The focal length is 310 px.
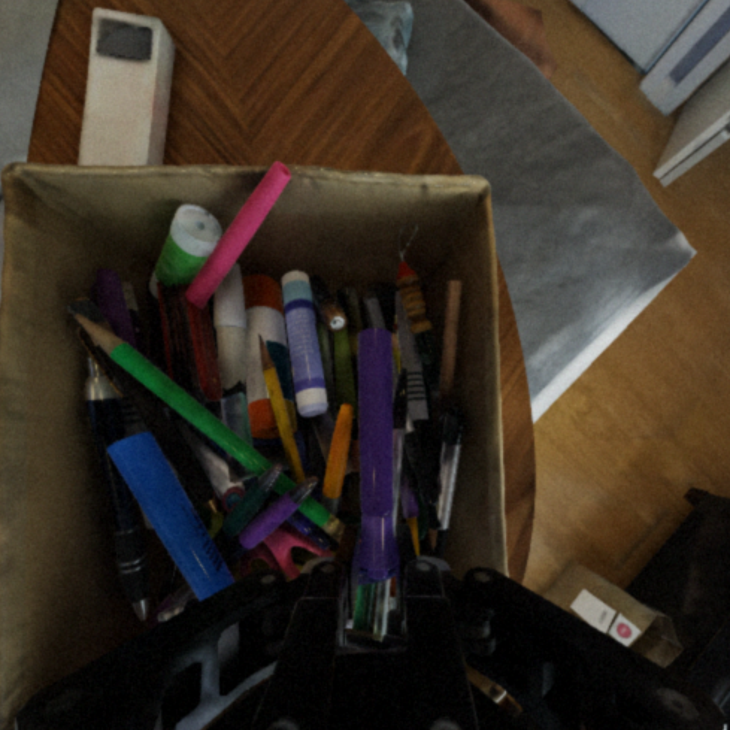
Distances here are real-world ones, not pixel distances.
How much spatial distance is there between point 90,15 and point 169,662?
0.417m

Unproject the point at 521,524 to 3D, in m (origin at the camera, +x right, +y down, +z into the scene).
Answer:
(0.126, 0.129, 0.225)

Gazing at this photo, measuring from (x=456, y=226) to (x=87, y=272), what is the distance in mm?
189

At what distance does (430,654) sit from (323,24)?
40.4cm

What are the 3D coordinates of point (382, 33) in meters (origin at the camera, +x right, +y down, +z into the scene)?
(0.046, -0.673, 0.754)

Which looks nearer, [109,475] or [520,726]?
[520,726]

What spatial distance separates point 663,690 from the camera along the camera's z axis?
0.160 feet

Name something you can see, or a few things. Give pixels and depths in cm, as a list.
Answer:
- pink marker (203,287): 18.0 cm
- black writing utensil (158,421): 16.2 cm
- dark pen (133,560): 15.5 cm
- white rectangular block (123,100): 25.4 cm
- purple marker (373,376): 15.6 cm

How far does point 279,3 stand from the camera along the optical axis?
293 millimetres

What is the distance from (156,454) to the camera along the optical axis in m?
0.151

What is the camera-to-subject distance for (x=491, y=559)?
0.127 meters

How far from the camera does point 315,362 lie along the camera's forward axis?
0.191 meters

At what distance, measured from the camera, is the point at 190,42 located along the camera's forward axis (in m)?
0.283

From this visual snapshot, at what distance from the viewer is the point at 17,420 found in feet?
0.425

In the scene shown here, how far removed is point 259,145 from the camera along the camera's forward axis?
271 millimetres

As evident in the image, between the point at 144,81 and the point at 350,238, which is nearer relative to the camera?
the point at 350,238

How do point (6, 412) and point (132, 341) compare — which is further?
point (132, 341)

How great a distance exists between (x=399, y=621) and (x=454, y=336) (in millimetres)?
157
